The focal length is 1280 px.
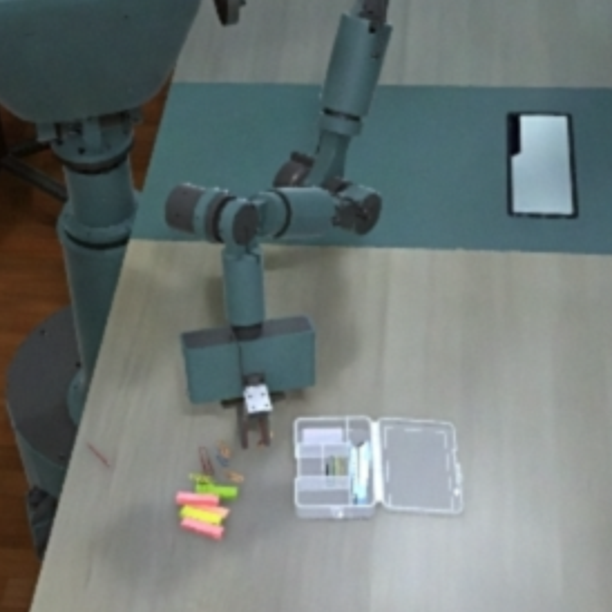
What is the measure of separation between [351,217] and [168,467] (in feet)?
1.27

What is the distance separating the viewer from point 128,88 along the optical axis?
5.671ft

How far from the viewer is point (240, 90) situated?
217.9cm

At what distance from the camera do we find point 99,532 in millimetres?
1518

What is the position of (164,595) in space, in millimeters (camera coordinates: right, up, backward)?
(-163, -334, -1451)

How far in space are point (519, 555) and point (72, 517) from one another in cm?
53.5

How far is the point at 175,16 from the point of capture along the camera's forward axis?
1.60m

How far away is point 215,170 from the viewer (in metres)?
2.03

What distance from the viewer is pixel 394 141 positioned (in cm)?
206.6

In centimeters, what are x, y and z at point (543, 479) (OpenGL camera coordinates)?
(28.8, -21.1, -157.1)

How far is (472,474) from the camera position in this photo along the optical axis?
1.58 m

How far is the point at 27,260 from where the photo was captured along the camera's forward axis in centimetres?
301.9

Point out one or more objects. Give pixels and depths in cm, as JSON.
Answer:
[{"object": "flat grey rectangle", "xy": [541, 186], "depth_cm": 197.3}, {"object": "clear plastic compartment box", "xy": [407, 450], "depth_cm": 159.5}]
